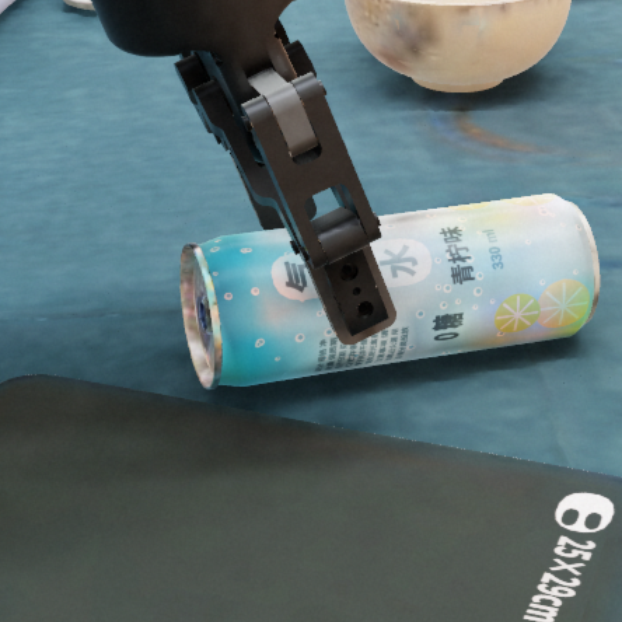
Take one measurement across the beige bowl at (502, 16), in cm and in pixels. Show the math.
True span ≈ 11.0 cm
Edge pixels: (347, 13), (568, 13)
Span in the image = 568 - 347 = 221 px
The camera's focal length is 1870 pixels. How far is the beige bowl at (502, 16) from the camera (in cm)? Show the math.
Depth = focal length · true span / span in the image = 1870 · 11.0 / 221 = 93.1 cm
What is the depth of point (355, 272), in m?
0.621
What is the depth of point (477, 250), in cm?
67.7
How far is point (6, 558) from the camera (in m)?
0.585
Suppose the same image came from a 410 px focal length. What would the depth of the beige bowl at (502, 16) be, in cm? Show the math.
Depth = focal length · true span / span in the image = 410 · 11.0 / 221 = 20.4 cm
